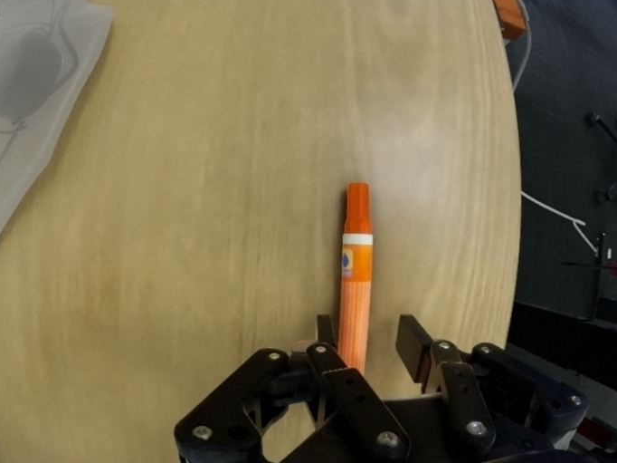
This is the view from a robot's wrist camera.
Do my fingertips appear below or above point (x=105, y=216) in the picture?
Below

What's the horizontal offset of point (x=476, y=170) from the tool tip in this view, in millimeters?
Right 79 millimeters

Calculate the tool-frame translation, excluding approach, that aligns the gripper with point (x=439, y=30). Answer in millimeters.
Right 66 millimeters, then up 200 millimeters

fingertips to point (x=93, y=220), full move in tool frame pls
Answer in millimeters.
Left 171 millimeters, then up 59 millimeters, then forward 17 millimeters

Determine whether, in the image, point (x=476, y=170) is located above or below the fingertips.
Above

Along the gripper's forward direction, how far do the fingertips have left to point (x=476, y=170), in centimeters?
3 centimeters

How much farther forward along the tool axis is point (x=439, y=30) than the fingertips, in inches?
2 inches

